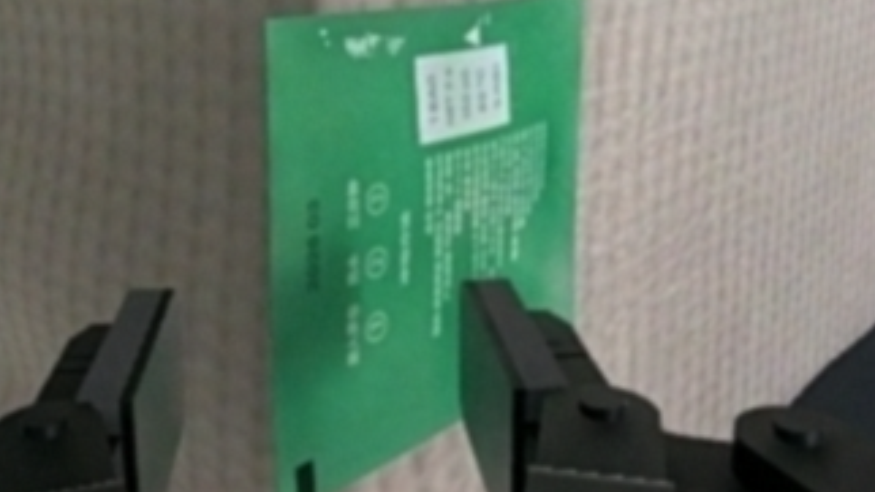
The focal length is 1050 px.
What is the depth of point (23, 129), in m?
0.270
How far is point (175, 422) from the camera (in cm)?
14.7
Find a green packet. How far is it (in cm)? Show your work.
Location: (479, 115)
Endpoints: (424, 8), (431, 437)
Size in the image = √((431 - 424)² + (437 - 8)²) = 429 px
Real size ≈ 8.3 cm
Depth = focal length · real size / size in the image = 1050 · 8.3 / 429 = 20.3 cm
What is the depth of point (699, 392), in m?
0.314
